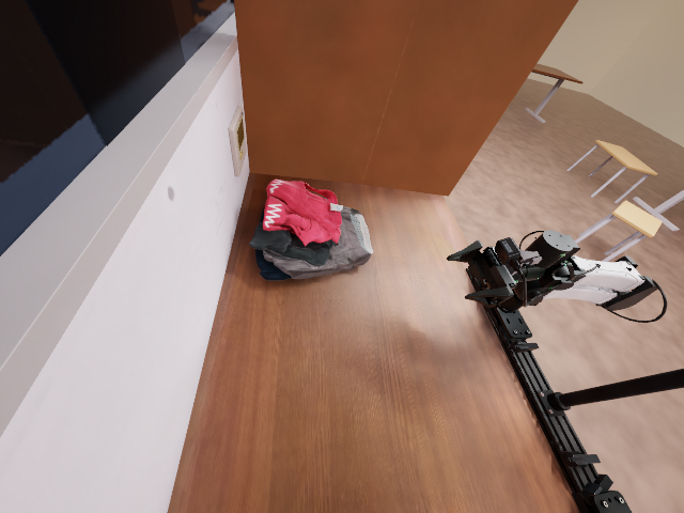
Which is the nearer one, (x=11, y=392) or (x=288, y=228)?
(x=11, y=392)

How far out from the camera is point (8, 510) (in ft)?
0.484

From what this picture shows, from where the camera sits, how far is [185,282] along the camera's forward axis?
38.9 centimetres

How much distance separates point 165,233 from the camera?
0.316 m

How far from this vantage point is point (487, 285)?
1.858ft

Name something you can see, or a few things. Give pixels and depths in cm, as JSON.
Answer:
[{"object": "red shirt", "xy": [285, 214], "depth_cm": 65.3}, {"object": "grey folded garment", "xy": [354, 237], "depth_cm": 74.9}, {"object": "dark navy garment", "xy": [268, 269], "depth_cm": 62.4}, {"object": "dark grey garment", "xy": [319, 252], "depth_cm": 64.5}]

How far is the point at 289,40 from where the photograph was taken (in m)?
0.629

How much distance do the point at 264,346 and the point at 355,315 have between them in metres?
0.229

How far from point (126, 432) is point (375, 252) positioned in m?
0.656

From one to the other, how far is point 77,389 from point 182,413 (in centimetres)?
26.9

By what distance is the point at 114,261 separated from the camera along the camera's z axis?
0.227 metres

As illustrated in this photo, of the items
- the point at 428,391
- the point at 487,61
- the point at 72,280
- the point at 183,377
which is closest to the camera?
the point at 72,280

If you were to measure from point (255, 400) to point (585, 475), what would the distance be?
684 mm

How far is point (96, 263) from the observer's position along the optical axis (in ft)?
0.670

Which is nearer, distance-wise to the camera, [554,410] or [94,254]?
[94,254]

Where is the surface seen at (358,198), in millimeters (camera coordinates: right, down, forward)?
(63, -223, 948)

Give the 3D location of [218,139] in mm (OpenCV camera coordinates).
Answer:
(-257, -244, 516)

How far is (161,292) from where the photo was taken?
12.46 inches
